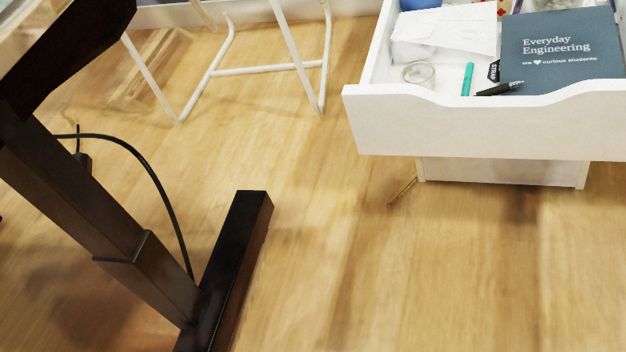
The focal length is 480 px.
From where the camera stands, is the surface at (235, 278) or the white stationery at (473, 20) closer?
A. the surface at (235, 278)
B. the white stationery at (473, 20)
B. the white stationery at (473, 20)
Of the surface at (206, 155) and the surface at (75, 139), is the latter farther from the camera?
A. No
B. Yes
B. Yes
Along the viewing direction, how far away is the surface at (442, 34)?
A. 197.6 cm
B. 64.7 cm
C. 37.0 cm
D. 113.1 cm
B. 64.7 cm
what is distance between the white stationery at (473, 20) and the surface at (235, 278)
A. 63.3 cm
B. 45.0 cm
A. 63.3 cm
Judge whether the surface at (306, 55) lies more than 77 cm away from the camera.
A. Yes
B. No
A. Yes
